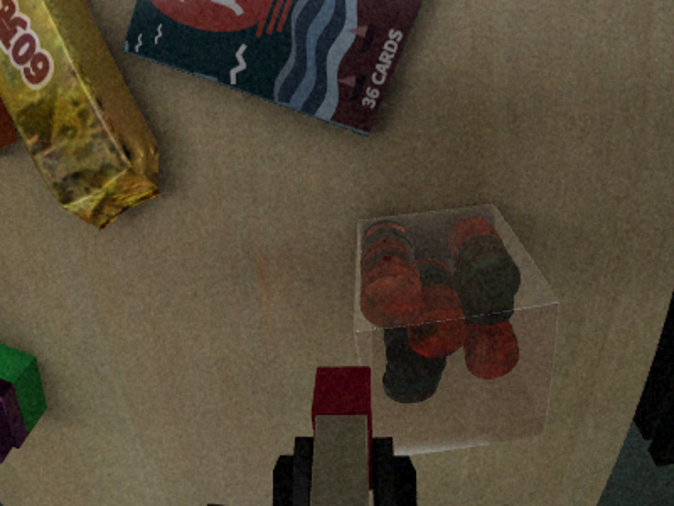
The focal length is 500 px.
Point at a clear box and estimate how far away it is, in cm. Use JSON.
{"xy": [438, 353], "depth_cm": 19.6}
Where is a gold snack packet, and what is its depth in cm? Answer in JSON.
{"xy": [7, 12], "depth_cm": 21.0}
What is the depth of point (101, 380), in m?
0.347
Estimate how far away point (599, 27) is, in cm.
26.1
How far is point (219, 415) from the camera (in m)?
0.356
